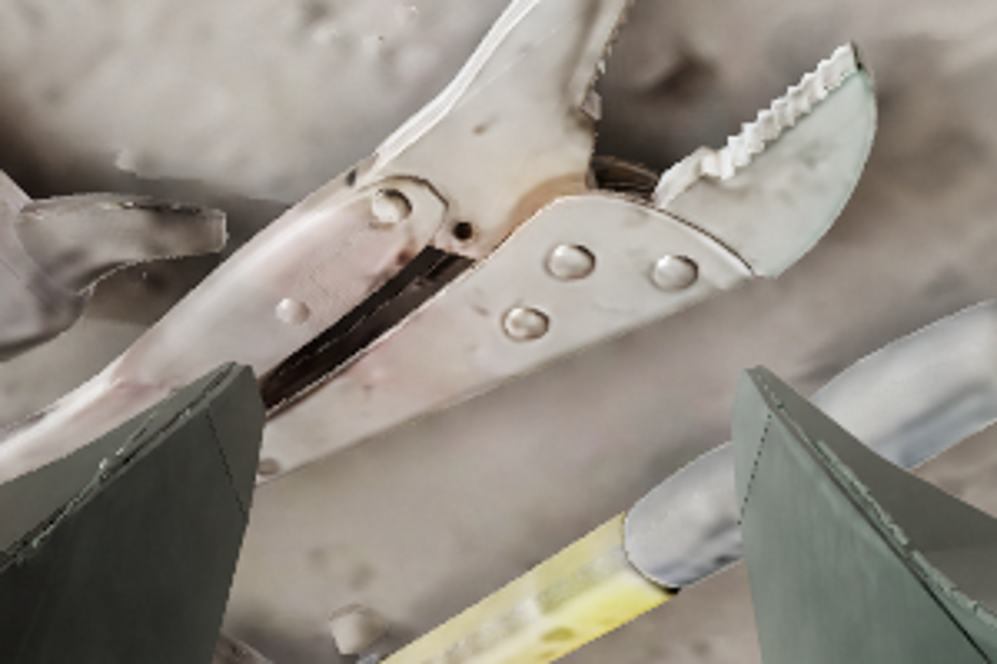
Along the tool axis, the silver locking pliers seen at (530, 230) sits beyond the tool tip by 56 mm.
